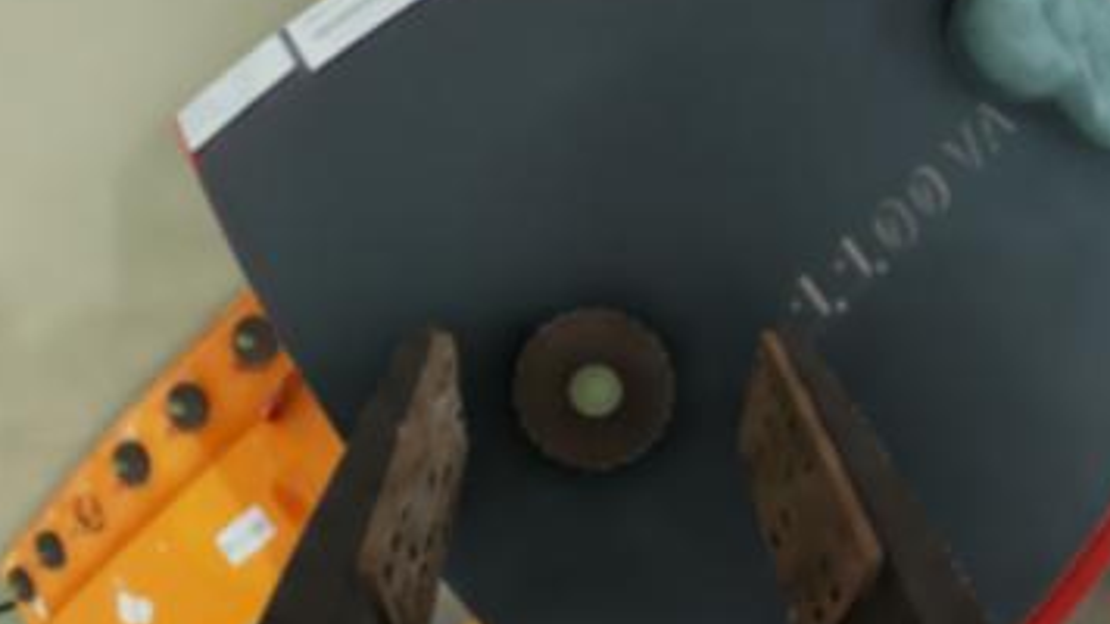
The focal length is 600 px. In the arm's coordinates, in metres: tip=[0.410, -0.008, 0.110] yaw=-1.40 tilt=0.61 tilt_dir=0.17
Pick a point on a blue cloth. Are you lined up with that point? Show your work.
Blue cloth: at (1036, 54)
Going straight down, the gripper lands at: (601, 391)
Gap right in the picture ≈ 0.123 m
Gap up in the picture ≈ 0.083 m
Picture right, in the arm's axes = (cos(yaw), sin(yaw)) = (cos(-1.40), sin(-1.40)) = (0.170, -0.985)
Picture up, in the arm's axes = (-sin(yaw), cos(yaw)) = (0.985, 0.170)
Move = gap right * picture right + gap up * picture up = 0.123 * (0.170, -0.985) + 0.083 * (0.985, 0.170) = (0.103, -0.107) m
Goal = tip + move = (0.410, -0.008) + (0.103, -0.107) = (0.513, -0.115) m
Distance to move = sqrt(0.103^2 + (-0.107)^2) = 0.149 m
Lined up (within 0.02 m)? 0.149 >= 0.02, so no
